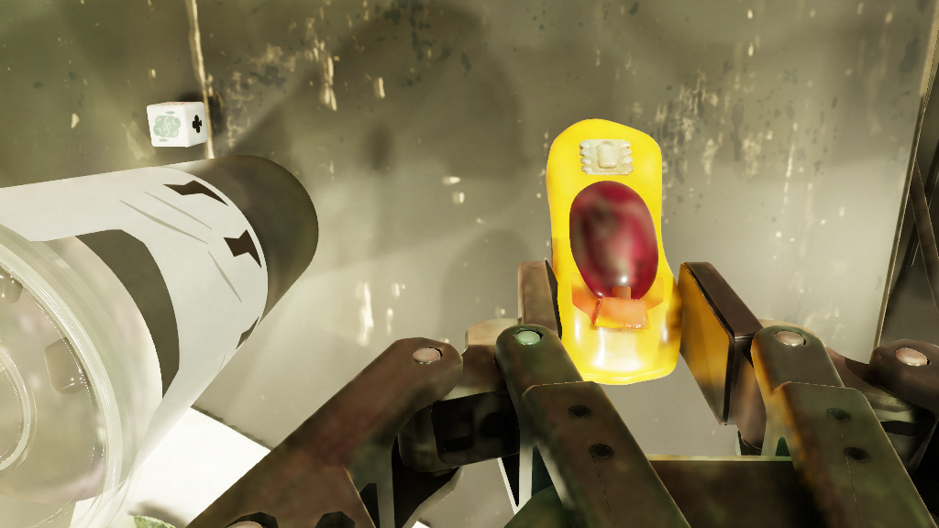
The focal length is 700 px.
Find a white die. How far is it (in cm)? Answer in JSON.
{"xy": [169, 118], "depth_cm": 26.9}
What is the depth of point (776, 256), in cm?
26.4
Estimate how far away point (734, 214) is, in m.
0.26
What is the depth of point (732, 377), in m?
0.14
